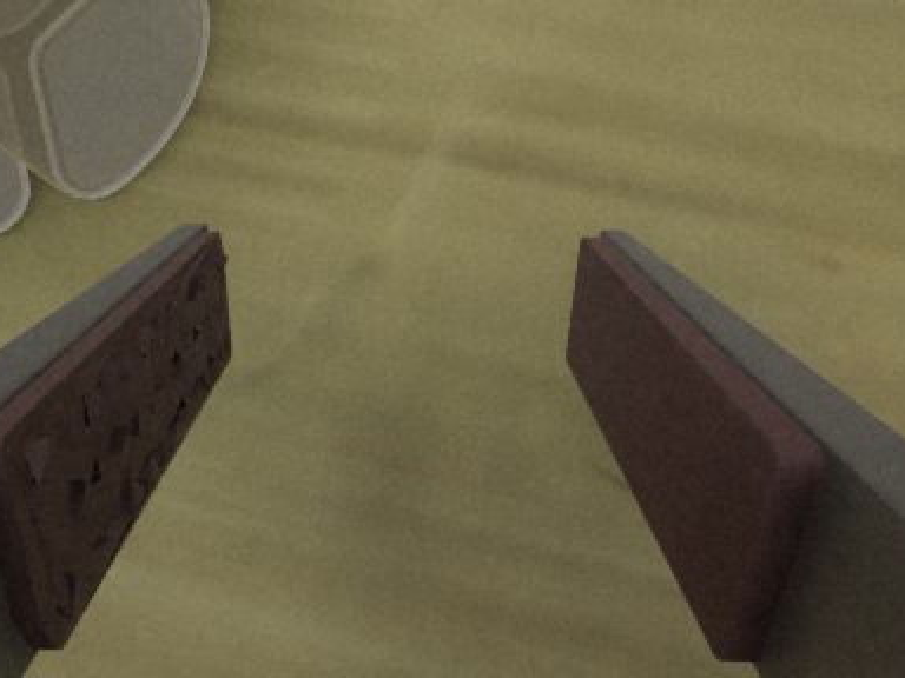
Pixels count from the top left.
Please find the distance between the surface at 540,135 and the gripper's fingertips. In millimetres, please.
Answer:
It measures 103 mm.
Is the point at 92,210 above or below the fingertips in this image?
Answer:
In the image, the point at 92,210 is above the fingertips.
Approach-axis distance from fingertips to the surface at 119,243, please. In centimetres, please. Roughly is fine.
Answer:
About 9 cm along the axis.
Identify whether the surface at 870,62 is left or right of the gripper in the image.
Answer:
I'm going with right.
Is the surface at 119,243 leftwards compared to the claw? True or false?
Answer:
true
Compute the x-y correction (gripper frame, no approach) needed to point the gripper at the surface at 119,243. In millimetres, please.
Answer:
You'd move 79 mm to the left and 16 mm down.
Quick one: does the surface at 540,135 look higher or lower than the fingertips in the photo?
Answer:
The surface at 540,135 is higher in the photo.
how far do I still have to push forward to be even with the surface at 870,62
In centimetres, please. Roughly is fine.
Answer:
Approximately 10 cm.
